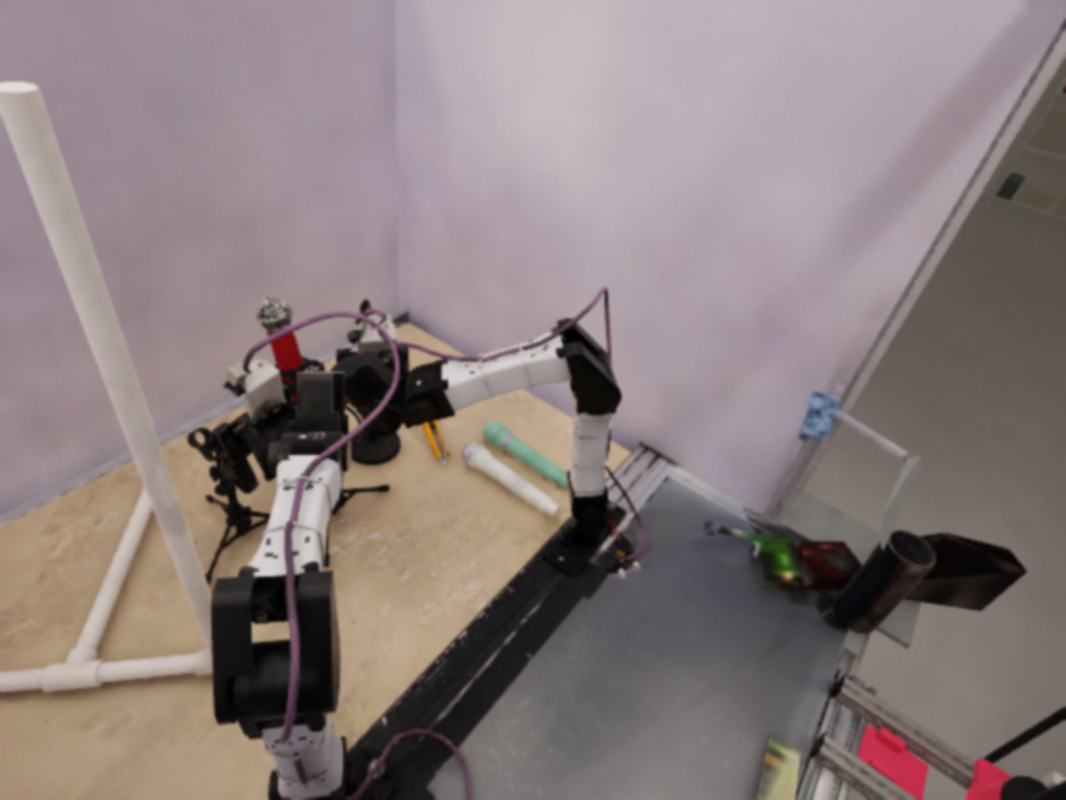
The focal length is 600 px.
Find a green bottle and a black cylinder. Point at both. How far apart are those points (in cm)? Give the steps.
Green bottle: pixel (767, 554), depth ≈ 111.9 cm
Black cylinder: pixel (858, 597), depth ≈ 103.0 cm
Gap in the image plane ≈ 13.2 cm
Depth gap = 111.9 - 103.0 = 8.9 cm
Total distance = √(gap in the image plane² + depth gap²) = √(13.2² + 8.9²) = 15.9 cm
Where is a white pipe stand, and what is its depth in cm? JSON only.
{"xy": [129, 399], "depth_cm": 55.8}
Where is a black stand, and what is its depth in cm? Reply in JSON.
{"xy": [242, 514], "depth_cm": 101.3}
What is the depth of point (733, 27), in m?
0.89
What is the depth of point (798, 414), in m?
1.12
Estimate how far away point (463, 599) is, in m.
1.02
